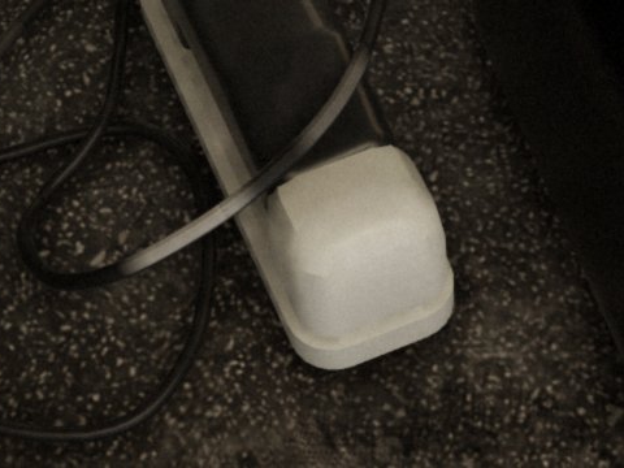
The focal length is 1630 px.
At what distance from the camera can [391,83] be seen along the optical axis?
54.2 centimetres

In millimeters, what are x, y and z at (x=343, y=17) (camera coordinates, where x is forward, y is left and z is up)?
(560, -11, 74)

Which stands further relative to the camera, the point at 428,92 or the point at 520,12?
the point at 428,92

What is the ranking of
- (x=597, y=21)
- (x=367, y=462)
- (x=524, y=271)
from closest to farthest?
(x=597, y=21)
(x=367, y=462)
(x=524, y=271)

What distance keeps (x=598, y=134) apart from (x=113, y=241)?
0.533ft

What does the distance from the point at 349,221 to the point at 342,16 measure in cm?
14.2

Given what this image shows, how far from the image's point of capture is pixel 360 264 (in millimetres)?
437

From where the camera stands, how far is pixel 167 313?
19.72 inches

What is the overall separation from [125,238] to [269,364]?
6.7 centimetres

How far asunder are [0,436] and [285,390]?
8.6 centimetres

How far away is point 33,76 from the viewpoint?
21.93 inches

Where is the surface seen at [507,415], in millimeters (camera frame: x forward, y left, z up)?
(473, -57, -53)

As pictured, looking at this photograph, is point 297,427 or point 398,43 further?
point 398,43

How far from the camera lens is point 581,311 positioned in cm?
48.9

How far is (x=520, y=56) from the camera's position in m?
0.496

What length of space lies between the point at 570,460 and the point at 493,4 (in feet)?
0.478

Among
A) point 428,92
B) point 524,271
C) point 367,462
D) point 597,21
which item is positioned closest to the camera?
point 597,21

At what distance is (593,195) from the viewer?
457mm

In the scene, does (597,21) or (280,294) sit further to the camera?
(280,294)

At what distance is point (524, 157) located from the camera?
52.1cm

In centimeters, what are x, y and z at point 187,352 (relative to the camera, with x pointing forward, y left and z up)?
(48.6, 3.7, -3.6)

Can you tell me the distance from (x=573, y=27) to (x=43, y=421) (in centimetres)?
19.2

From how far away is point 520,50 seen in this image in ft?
1.621
